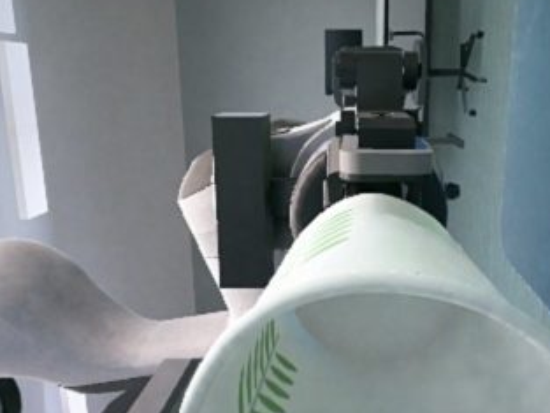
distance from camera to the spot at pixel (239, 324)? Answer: The spot at pixel (239, 324) sits about 0.079 m away.
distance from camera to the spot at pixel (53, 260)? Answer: The spot at pixel (53, 260) sits about 0.458 m away.
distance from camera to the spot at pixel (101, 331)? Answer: The spot at pixel (101, 331) sits about 0.438 m away.
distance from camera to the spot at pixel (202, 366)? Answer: The spot at pixel (202, 366) sits about 0.081 m away.
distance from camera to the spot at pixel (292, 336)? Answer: The spot at pixel (292, 336) sits about 0.154 m away.
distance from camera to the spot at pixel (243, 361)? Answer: The spot at pixel (243, 361) sits about 0.113 m away.
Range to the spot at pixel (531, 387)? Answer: Its depth is about 0.099 m.
